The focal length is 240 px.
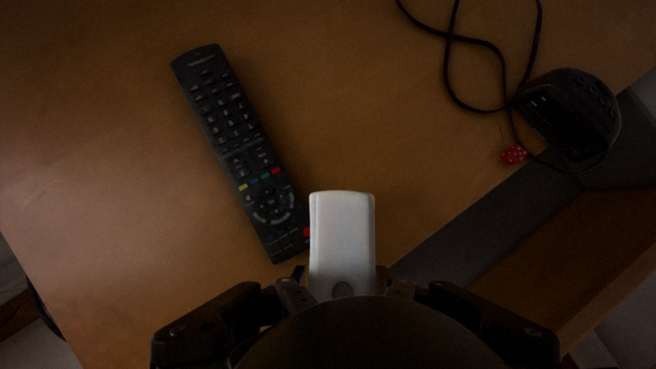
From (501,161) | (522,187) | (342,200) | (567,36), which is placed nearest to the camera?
(342,200)

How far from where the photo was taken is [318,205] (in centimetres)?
16.6

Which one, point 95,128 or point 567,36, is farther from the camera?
point 567,36

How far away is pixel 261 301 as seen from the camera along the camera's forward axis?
0.409 feet

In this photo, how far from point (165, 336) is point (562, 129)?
14.27 inches

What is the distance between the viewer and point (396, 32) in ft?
0.881

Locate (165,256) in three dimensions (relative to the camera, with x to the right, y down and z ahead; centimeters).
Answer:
(-15.3, 6.8, 22.2)

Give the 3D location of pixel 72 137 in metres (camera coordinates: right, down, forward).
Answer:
(-0.245, -0.045, 0.227)

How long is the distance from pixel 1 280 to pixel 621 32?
155.0 centimetres

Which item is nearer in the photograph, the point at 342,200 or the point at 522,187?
the point at 342,200

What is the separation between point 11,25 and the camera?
0.234 meters

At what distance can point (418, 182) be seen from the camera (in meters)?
0.251

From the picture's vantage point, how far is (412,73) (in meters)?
0.265

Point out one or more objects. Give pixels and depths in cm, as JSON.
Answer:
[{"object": "small red die", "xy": [513, 155], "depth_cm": 24.7}, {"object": "black remote control", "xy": [246, 138], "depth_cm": 21.5}, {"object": "black digital clock", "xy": [569, 98], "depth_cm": 22.9}]

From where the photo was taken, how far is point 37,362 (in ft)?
2.807

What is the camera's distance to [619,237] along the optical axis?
0.366m

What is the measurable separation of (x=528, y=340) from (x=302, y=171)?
199 mm

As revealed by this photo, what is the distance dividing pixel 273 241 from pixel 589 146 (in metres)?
0.330
